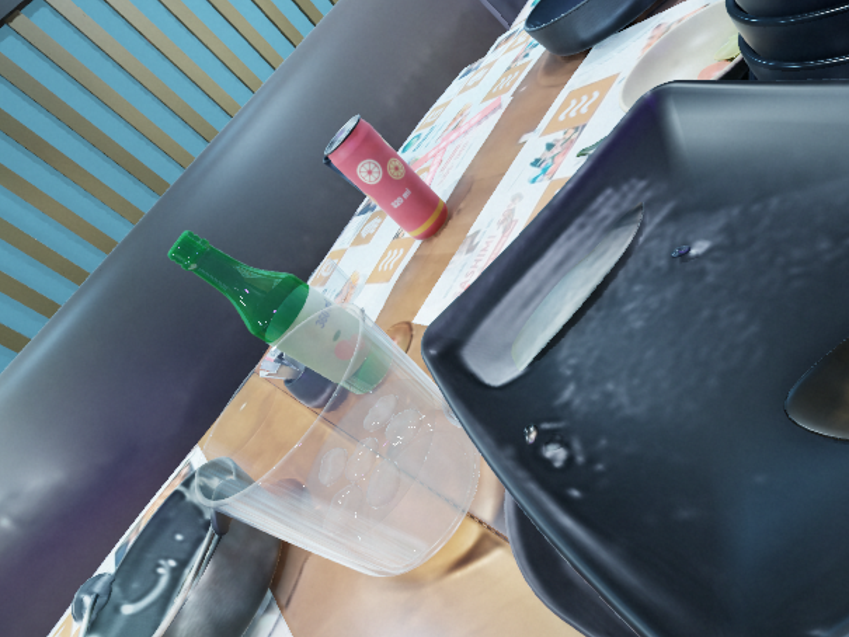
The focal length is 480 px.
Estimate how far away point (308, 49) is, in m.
1.459
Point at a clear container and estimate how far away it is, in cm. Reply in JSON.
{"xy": [319, 397], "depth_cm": 35.5}
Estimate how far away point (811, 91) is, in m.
0.148
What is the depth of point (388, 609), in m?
0.290
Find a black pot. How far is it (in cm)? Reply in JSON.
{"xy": [198, 547], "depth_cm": 46.6}
